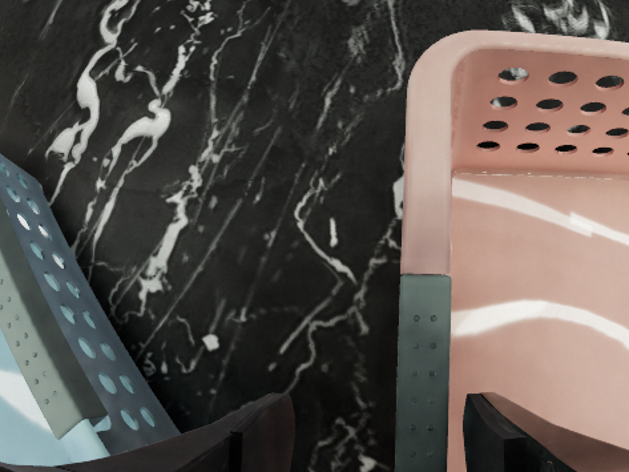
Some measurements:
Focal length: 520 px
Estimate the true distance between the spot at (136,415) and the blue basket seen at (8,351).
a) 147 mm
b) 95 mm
b) 95 mm
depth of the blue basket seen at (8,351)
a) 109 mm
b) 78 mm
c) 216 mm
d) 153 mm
c) 216 mm
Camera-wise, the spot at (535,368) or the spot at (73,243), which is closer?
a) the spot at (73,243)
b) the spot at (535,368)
b) the spot at (535,368)
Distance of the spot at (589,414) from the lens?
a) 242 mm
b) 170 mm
b) 170 mm
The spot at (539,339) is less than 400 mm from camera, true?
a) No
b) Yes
b) Yes
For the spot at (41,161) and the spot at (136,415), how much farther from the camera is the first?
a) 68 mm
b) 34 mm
a) 68 mm
